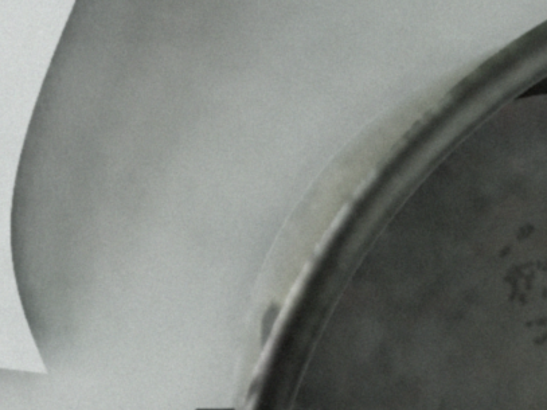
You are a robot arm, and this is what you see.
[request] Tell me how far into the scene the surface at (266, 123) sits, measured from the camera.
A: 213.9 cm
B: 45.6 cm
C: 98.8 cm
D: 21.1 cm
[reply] D
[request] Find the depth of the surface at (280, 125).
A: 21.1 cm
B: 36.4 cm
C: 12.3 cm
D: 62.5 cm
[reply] A
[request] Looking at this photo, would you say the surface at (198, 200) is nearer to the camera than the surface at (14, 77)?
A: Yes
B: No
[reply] B
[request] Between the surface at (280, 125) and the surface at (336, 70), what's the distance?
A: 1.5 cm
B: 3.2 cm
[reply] A
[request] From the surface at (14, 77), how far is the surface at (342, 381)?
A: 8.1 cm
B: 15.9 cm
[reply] A
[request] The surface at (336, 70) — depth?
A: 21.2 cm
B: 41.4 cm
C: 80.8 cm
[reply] A
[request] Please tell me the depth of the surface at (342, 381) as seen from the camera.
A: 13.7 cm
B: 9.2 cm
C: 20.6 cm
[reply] C
